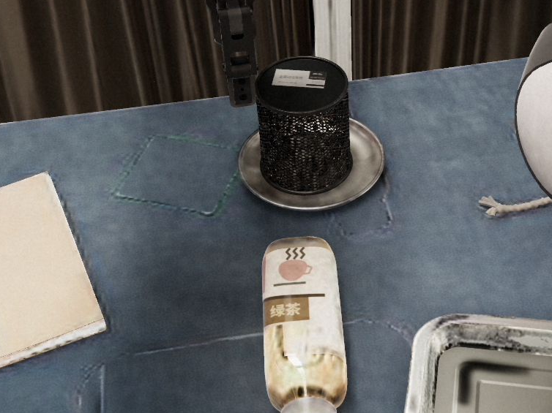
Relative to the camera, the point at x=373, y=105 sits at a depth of 104.8 cm.
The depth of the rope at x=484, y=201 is 93.2 cm.
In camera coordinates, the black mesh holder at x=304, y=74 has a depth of 93.4 cm.
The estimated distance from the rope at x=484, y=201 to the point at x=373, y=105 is 17.5 cm.
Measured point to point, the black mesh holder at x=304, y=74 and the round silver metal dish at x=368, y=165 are 11.2 cm apart.
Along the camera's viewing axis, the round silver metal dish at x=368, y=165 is 98.1 cm out.
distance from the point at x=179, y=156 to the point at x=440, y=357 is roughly 34.0 cm
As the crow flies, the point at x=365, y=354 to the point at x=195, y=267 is 17.4 cm.
